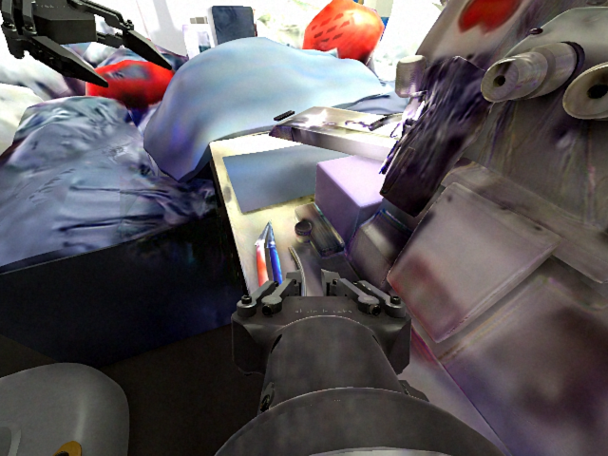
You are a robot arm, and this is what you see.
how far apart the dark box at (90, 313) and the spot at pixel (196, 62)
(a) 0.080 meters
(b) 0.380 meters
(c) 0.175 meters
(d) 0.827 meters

(d) 0.827 meters

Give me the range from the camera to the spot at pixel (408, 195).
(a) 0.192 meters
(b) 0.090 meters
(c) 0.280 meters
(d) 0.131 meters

(a) 0.192 meters

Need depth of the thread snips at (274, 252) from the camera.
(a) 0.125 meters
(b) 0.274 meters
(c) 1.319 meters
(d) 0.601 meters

(b) 0.274 meters

